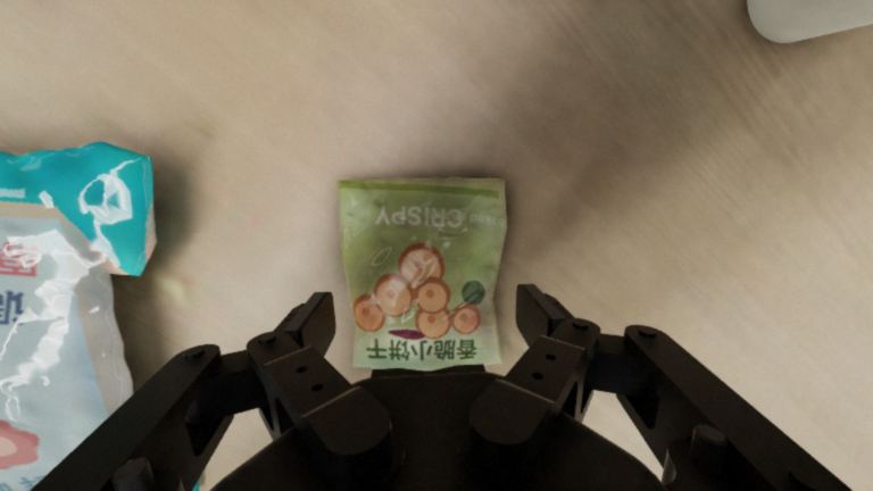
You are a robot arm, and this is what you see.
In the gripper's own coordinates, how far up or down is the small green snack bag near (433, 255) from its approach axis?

For the arm to point straight at the small green snack bag near (433, 255), its up/down shift in the tool frame is 2.0 cm up.

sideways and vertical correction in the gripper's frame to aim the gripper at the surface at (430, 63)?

Aligning the claw with the surface at (430, 63) in the tool frame takes 0.4 cm to the right and 11.6 cm up.

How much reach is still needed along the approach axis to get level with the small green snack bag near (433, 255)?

Ignoring sideways offset, the small green snack bag near (433, 255) is ahead of the fingertips along the gripper's pointing direction by 1.3 cm.

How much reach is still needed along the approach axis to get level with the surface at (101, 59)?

Ignoring sideways offset, the surface at (101, 59) is ahead of the fingertips along the gripper's pointing direction by 4.2 cm.

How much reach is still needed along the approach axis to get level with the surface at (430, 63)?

Ignoring sideways offset, the surface at (430, 63) is ahead of the fingertips along the gripper's pointing direction by 4.2 cm.

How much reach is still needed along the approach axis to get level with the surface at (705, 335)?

Ignoring sideways offset, the surface at (705, 335) is ahead of the fingertips along the gripper's pointing direction by 4.2 cm.

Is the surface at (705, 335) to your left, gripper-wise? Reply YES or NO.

NO

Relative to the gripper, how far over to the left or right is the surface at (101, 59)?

The TCP must translate sideways to align with the surface at (101, 59), by 16.1 cm to the left.

